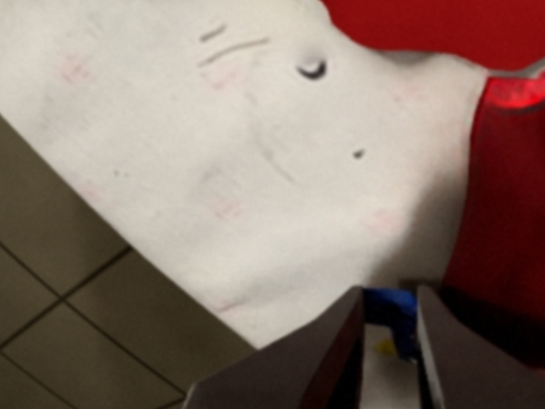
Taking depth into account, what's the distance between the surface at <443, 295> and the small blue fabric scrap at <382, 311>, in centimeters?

2.0 centimeters

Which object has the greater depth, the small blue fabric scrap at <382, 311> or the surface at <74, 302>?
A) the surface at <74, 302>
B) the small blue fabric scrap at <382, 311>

A

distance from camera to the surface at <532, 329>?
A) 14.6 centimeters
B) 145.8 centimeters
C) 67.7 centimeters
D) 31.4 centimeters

A

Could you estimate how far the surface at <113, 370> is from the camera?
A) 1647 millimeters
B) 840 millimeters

A

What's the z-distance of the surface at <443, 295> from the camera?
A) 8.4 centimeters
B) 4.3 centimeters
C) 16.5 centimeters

C

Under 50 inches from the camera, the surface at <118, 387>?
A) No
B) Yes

A

